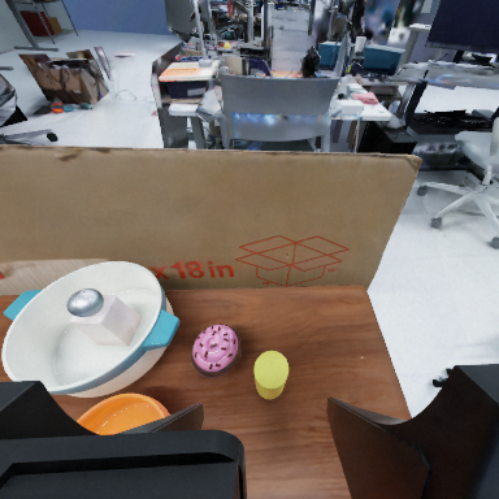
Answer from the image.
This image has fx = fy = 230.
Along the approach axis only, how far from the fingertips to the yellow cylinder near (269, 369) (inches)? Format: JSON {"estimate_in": 2.0}
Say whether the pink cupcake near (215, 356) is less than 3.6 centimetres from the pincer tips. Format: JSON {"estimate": false}
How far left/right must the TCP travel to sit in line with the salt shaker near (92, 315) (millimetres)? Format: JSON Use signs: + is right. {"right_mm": -161}
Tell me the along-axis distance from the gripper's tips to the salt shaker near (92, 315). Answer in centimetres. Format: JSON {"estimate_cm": 8.9}
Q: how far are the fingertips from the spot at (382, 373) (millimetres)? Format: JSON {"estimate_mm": 172}
